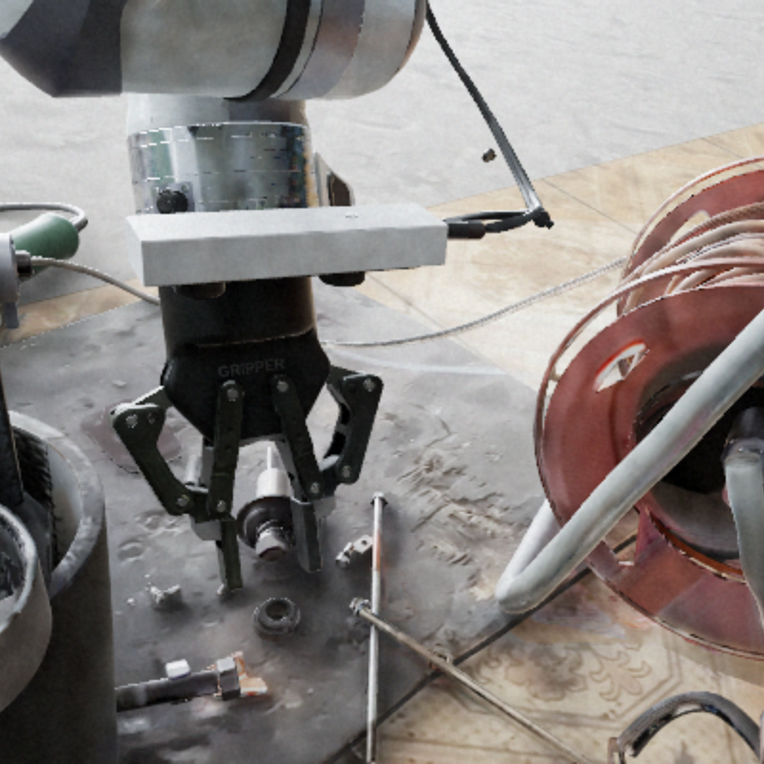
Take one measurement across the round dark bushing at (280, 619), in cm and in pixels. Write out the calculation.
True size ≈ 2.5 cm
Edges: (252, 619), (301, 619)
Size in pixels = 301 − 252 = 49 px
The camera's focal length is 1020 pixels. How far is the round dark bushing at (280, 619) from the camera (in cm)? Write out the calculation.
Distance from the camera = focal length × true size / size in pixels = 1020 × 2.5 / 49 = 52.0 cm
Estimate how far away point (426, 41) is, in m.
1.448
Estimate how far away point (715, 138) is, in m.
1.313
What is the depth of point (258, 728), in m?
0.489
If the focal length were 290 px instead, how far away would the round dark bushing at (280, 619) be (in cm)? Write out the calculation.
Distance from the camera = focal length × true size / size in pixels = 290 × 2.5 / 49 = 14.8 cm
